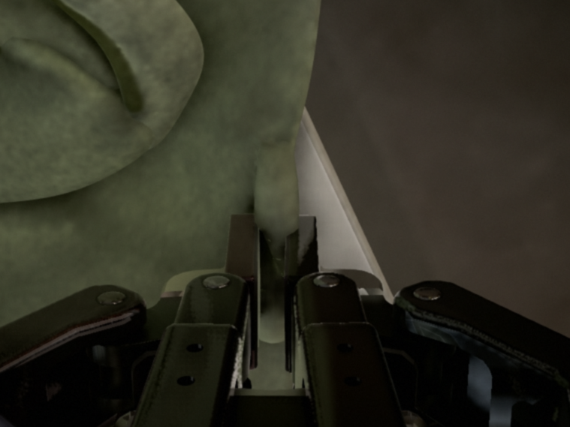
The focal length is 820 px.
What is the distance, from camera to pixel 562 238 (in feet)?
3.344

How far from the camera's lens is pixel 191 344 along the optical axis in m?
0.123

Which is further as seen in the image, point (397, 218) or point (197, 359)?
point (397, 218)

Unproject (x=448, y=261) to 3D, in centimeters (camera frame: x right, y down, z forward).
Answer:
(20.5, 6.0, 102.7)

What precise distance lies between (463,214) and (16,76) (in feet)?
2.916

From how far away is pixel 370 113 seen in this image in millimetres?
963

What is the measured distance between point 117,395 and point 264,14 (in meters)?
0.088

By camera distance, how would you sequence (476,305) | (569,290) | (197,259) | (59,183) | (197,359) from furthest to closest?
(569,290), (197,259), (59,183), (476,305), (197,359)

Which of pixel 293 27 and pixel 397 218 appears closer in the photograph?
pixel 293 27

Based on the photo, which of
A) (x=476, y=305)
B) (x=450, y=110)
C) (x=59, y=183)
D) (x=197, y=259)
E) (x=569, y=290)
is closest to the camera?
(x=476, y=305)

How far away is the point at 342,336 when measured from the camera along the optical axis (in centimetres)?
12.5

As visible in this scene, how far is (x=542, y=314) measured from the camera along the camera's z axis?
105.4 cm

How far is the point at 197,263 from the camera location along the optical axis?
205 mm

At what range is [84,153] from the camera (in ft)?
0.558

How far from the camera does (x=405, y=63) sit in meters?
0.944

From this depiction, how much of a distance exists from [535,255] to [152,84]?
93.3 cm

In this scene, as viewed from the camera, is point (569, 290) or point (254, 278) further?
point (569, 290)

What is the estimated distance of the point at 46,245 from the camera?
20.4cm

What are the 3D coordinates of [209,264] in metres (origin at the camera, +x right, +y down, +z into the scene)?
(-0.019, 0.013, 0.205)

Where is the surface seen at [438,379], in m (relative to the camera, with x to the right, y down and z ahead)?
(0.028, 0.030, 0.149)

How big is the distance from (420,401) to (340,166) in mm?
843

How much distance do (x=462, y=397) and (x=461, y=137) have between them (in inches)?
33.39

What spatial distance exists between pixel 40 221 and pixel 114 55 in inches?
2.52
